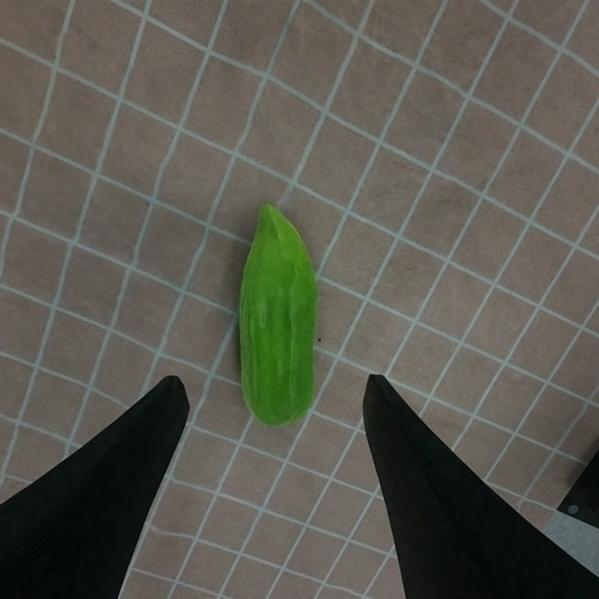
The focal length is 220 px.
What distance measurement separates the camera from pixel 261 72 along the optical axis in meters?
0.133

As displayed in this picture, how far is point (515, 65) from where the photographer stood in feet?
0.456

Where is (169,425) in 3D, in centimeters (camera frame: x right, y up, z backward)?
(-5.0, -4.8, -8.5)

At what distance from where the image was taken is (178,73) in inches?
5.31

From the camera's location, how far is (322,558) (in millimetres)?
189

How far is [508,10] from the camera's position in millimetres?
134

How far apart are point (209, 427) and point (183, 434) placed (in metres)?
0.020

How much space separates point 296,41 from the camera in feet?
0.431

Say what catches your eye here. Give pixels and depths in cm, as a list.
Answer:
- green vegetable (285, 367): 11.7 cm

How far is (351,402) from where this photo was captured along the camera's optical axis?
16.9 cm

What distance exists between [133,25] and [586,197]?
0.308 meters

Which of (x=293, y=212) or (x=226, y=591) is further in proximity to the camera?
(x=226, y=591)

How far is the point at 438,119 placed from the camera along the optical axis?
0.465 feet

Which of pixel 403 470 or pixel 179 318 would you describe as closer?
pixel 403 470

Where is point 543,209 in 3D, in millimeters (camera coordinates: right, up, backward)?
(167, 62, -152)

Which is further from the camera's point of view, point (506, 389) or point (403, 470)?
point (506, 389)

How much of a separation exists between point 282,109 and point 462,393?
0.769 feet

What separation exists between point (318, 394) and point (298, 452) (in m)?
0.051
